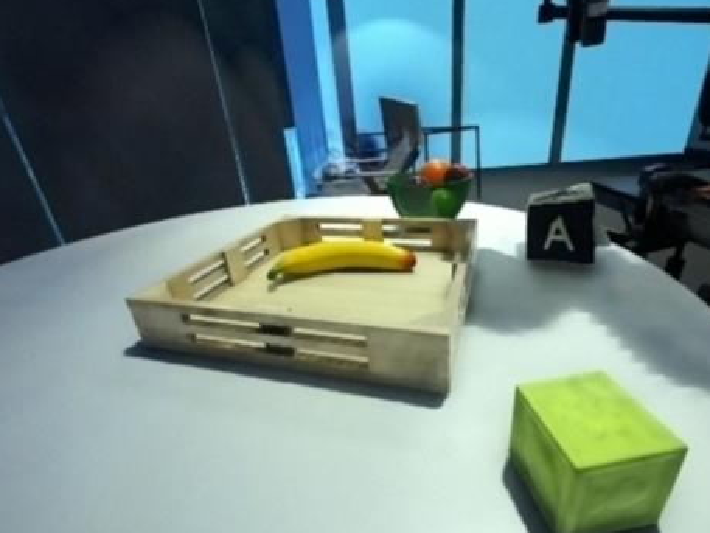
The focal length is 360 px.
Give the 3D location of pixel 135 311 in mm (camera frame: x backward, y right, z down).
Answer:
(-359, -201, 44)

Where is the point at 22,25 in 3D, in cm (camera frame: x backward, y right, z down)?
(-97.1, -79.2, -57.8)

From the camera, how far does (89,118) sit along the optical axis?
1.157 meters

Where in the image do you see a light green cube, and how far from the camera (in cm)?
(612, 482), 15.1 cm

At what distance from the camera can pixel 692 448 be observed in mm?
199

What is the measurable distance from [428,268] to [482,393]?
0.738ft

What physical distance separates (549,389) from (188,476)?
220 mm

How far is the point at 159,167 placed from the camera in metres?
1.500

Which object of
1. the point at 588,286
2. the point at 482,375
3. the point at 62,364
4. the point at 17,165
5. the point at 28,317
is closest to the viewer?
the point at 482,375

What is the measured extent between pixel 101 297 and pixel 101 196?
837 millimetres

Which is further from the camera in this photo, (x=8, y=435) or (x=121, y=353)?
(x=121, y=353)

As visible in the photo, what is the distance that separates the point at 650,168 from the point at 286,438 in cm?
63.2

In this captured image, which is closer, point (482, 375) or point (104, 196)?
point (482, 375)

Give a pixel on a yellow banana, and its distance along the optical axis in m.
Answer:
(291, 263), 0.464 m

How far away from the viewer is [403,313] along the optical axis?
1.212ft

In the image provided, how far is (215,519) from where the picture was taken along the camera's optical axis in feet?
0.664

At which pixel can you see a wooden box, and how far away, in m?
[372, 308], 0.385 m

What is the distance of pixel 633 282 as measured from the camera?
386mm

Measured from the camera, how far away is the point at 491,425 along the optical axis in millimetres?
234

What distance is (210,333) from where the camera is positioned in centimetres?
33.3
